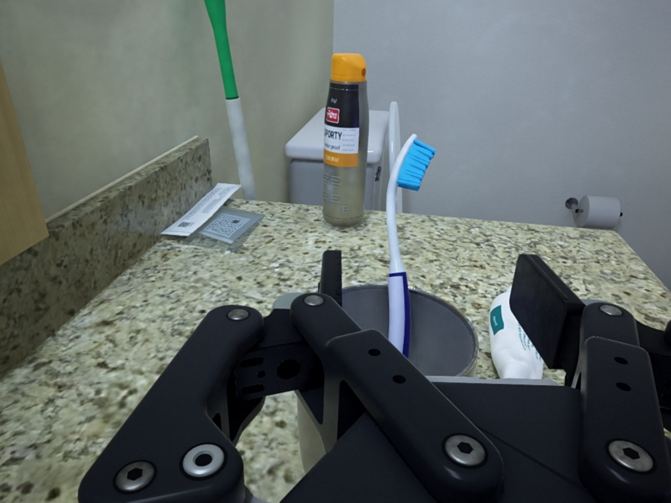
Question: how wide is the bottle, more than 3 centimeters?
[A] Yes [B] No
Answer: A

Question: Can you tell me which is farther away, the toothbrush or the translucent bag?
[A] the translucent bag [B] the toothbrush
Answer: A

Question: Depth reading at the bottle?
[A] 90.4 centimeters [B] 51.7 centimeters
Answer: B

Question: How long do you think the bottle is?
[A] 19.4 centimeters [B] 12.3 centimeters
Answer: A

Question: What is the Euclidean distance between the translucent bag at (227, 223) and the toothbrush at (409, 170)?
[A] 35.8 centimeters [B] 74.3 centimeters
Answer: A

